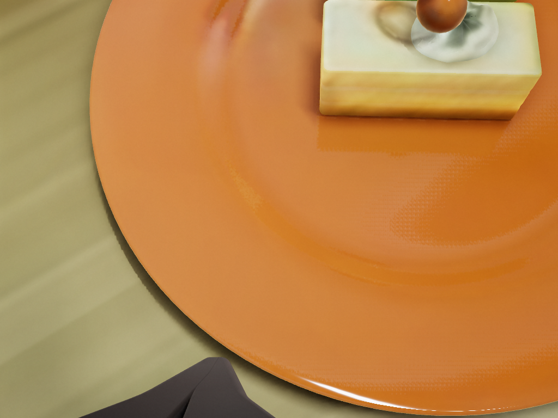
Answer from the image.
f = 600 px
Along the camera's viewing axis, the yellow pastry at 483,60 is 18 cm out.
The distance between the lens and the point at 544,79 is 21 cm.
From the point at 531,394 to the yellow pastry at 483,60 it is 10 cm.
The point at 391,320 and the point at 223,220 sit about 6 cm from each other.
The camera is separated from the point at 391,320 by 17 cm.
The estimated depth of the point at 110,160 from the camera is 19 cm.
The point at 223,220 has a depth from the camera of 19 cm.
